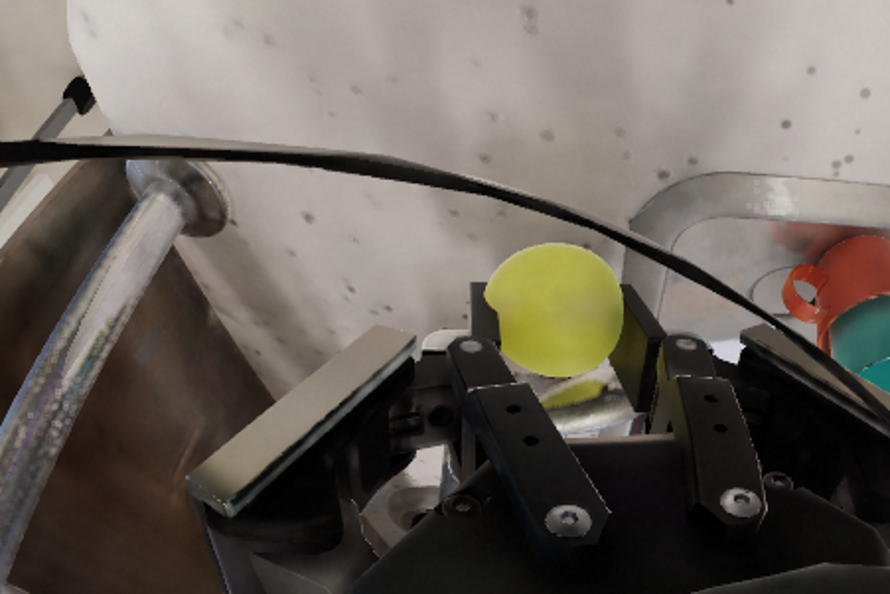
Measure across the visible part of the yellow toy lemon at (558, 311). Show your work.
Physical size ≈ 3.7 cm
Endpoints: (537, 244), (579, 374)
Size in pixels = √((579 − 537)² + (374 − 244)²) = 137 px
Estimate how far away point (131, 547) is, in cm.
18.8
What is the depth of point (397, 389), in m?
0.11
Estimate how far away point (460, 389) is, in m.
0.11
